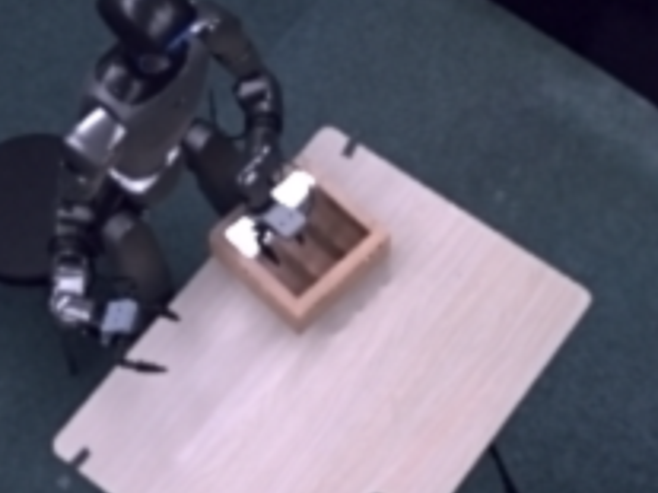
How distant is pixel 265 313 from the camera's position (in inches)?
93.54

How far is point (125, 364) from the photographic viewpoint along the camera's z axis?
2.09 metres

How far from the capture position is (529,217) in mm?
3160

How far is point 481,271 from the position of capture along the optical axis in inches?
94.95

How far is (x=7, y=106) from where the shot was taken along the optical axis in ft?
10.82

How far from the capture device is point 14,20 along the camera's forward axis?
341.2cm

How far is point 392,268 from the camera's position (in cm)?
241.5

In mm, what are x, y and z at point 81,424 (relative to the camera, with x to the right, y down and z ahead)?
(-428, 307, 2284)

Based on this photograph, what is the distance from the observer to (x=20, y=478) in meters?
2.88

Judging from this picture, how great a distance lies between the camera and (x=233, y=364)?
233.3cm
